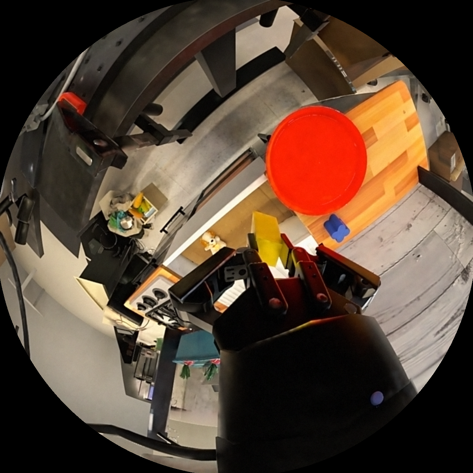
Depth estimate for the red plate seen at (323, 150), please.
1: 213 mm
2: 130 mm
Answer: 1: 213 mm
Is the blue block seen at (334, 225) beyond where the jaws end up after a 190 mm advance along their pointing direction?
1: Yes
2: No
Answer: 2: No
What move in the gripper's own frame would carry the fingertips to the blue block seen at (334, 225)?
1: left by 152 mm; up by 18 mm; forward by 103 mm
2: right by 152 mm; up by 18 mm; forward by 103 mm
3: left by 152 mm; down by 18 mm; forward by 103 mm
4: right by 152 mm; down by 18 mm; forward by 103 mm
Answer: 4: right by 152 mm; down by 18 mm; forward by 103 mm
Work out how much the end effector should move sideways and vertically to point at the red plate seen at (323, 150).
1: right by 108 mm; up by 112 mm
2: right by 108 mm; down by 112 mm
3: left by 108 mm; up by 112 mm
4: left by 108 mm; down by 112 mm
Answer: 1: right by 108 mm; up by 112 mm
